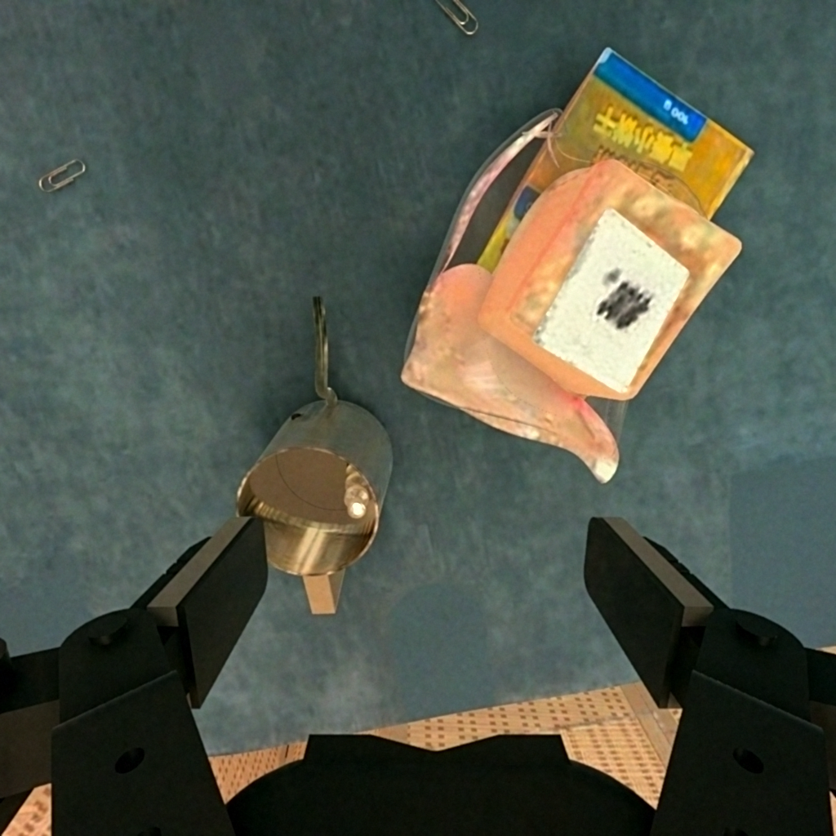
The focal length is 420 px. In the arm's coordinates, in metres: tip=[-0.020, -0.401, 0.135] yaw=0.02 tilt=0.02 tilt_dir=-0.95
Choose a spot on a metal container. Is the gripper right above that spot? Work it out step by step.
Metal container: at (300, 455)
Going straight down, the gripper lands at: (418, 412)
Error right in the picture ≈ -0.075 m
Error up in the picture ≈ -0.029 m
Picture right, in the arm's axes = (cos(yaw), sin(yaw)) = (cos(0.02), sin(0.02)) = (1.000, 0.020)
Picture up, in the arm's axes = (-sin(yaw), cos(yaw)) = (-0.020, 1.000)
Move = error right * picture right + error up * picture up = -0.075 * (1.000, 0.020) + (-0.029) * (-0.020, 1.000) = (-0.074, -0.031) m
Target = tip + move = (-0.020, -0.401) + (-0.074, -0.031) = (-0.094, -0.432) m
Length of the move = sqrt((-0.074)^2 + (-0.031)^2) = 0.080 m
Lined up (within 0.02 m)? 0.080 >= 0.02, so no
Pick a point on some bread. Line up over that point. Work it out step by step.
Bread: at (552, 253)
Going straight down, the gripper lands at: (418, 412)
Error right in the picture ≈ 0.053 m
Error up in the picture ≈ 0.084 m
Picture right, in the arm's axes = (cos(yaw), sin(yaw)) = (cos(0.02), sin(0.02)) = (1.000, 0.020)
Picture up, in the arm's axes = (-sin(yaw), cos(yaw)) = (-0.020, 1.000)
Move = error right * picture right + error up * picture up = 0.053 * (1.000, 0.020) + 0.084 * (-0.020, 1.000) = (0.051, 0.085) m
Target = tip + move = (-0.020, -0.401) + (0.051, 0.085) = (0.031, -0.316) m
Length of the move = sqrt(0.051^2 + 0.085^2) = 0.099 m
Lined up to begin with (within 0.02 m)? 0.099 >= 0.02, so no
